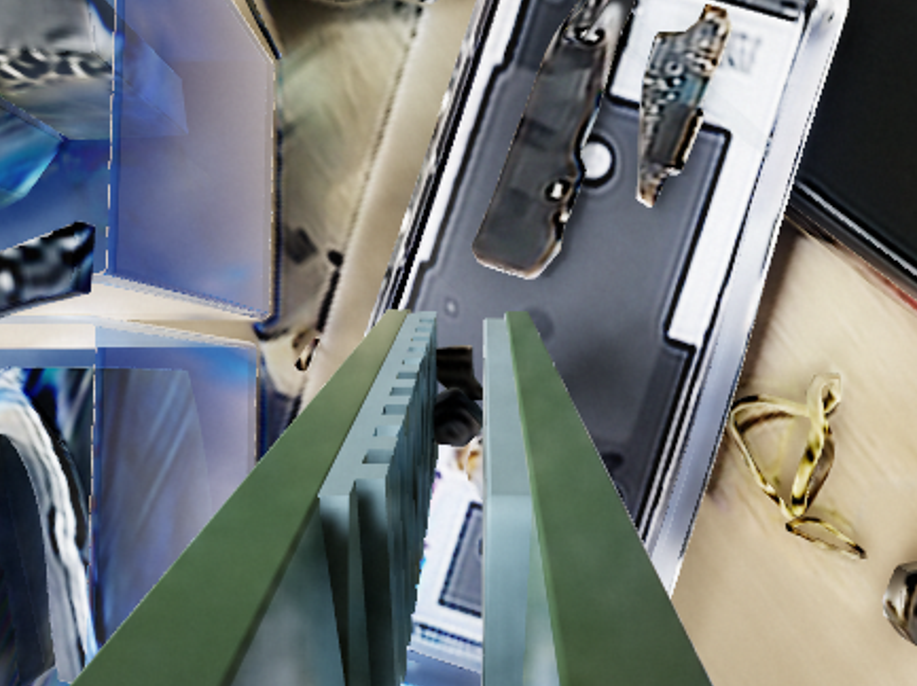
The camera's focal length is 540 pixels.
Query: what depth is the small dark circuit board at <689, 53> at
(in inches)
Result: ~4.5 in
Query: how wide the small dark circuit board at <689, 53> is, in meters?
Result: ~0.014 m
